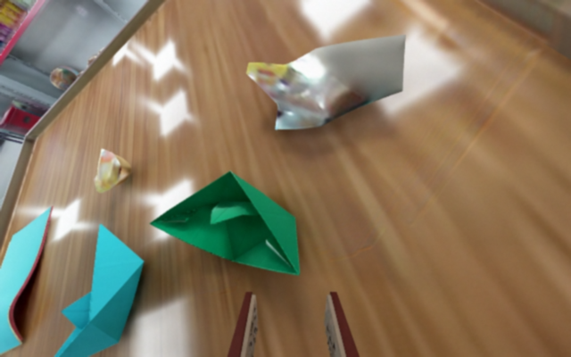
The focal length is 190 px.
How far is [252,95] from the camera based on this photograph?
0.283 m

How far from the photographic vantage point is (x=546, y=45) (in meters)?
0.150

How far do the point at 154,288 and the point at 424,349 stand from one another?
30.9cm

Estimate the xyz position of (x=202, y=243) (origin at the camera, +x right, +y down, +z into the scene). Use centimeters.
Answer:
(-9.3, 7.2, 21.0)

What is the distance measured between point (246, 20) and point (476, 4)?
325mm

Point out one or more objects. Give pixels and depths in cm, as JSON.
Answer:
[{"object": "silvery snack bag", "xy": [333, 92], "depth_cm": 18.0}, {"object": "cyan paper sheet", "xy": [11, 278], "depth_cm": 45.6}, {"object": "small pale yellow wrapper", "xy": [111, 176], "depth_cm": 33.4}, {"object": "cyan paper boat", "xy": [111, 294], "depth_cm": 23.5}, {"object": "green paper boat", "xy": [244, 220], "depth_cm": 22.4}]

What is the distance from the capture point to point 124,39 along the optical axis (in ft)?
1.974

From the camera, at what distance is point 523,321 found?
0.118m

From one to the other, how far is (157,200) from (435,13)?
17.27 inches

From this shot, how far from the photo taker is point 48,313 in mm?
364

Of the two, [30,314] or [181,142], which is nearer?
[181,142]

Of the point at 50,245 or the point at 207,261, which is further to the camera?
the point at 50,245

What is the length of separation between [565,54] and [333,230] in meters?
0.223

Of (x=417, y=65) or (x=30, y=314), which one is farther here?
(x=30, y=314)

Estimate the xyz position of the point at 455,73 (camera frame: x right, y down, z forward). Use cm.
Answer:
(15.6, -9.6, 17.3)

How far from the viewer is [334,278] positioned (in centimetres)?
17.0

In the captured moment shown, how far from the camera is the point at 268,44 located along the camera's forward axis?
0.984 feet

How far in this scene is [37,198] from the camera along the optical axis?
0.569 metres
